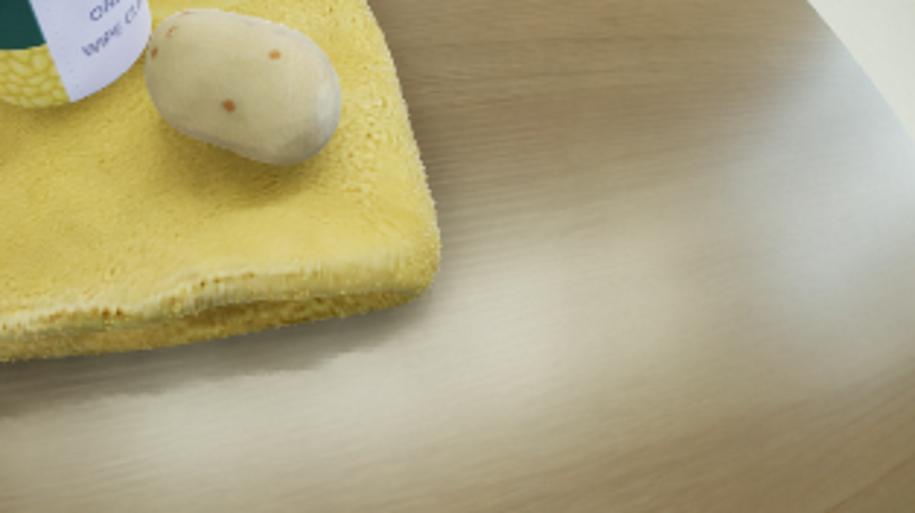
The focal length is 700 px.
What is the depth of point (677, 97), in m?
0.262
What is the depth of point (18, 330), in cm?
16.5
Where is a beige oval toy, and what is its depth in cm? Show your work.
Pixel: (246, 80)
Edges: (222, 148), (264, 20)
Size in pixels = sqrt((264 - 222)^2 + (148 - 20)^2) = 135 px
Physical size ≈ 3.5 cm
Distance = focal length * physical size / size in pixels = 700 * 3.5 / 135 = 18.1 cm
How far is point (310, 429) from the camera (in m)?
0.186
